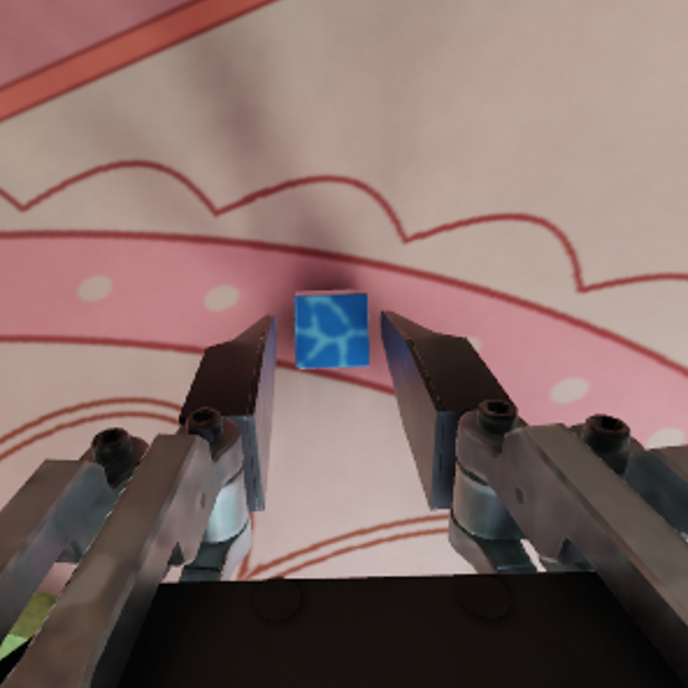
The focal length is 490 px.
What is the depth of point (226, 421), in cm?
7.6
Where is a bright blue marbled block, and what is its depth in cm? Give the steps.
Location: (335, 338)
Edges: (330, 290), (333, 366)
Span in the image = sqrt((333 - 330)^2 + (366 - 290)^2) = 76 px
True span ≈ 2.1 cm
Depth = focal length * true span / span in the image = 490 * 2.1 / 76 = 13.5 cm
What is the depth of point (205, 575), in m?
0.071
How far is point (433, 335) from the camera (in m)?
0.104
